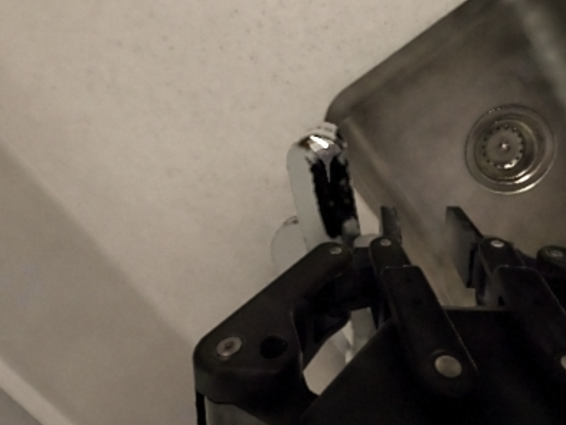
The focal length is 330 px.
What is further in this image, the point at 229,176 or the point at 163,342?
the point at 163,342

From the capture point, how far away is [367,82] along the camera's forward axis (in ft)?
1.201

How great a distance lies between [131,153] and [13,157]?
0.091 meters

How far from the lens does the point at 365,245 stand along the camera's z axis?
0.133 m

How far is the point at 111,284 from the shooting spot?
1.106ft

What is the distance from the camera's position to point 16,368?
269mm

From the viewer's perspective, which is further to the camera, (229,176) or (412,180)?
(412,180)

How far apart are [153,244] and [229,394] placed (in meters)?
0.270

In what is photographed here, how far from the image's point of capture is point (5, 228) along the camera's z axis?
0.978 ft

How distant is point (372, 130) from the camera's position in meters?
0.393

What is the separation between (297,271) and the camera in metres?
0.111

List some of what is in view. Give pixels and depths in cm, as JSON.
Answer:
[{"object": "sink drain strainer", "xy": [514, 151], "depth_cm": 37.9}, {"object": "faucet spout", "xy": [327, 176], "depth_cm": 12.6}]

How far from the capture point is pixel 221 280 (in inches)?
13.32

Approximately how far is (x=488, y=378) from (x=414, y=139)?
36.2cm

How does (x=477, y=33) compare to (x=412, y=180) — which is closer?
(x=477, y=33)

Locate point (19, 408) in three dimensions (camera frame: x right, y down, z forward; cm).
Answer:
(-14.2, 10.4, 27.5)

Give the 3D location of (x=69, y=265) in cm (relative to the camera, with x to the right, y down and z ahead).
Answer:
(-14.9, 2.9, 31.9)

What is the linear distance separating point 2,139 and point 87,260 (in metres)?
0.118
